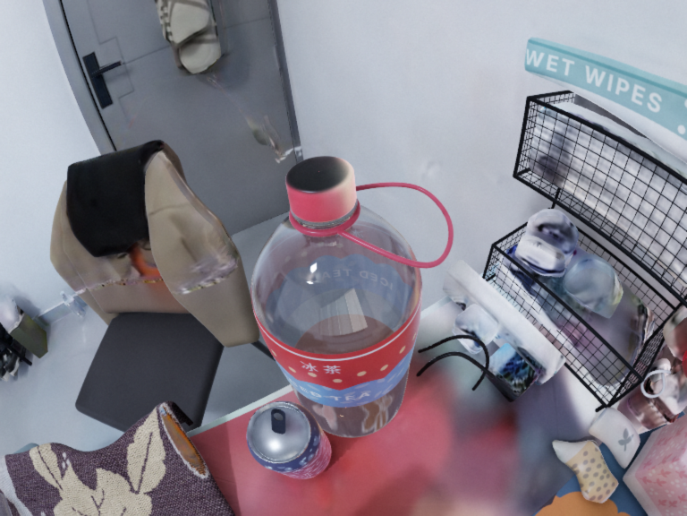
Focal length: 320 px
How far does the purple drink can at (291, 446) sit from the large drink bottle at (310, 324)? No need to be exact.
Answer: 5 inches.
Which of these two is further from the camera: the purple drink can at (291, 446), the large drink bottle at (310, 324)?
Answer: The purple drink can.
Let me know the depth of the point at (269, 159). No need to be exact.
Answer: 60 inches.
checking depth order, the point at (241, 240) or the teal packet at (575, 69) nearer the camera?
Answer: The teal packet at (575, 69).
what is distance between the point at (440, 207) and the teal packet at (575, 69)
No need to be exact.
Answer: 10 inches.
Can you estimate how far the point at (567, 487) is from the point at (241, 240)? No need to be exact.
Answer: 66 inches.
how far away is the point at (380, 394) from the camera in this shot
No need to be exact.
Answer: 9 inches.
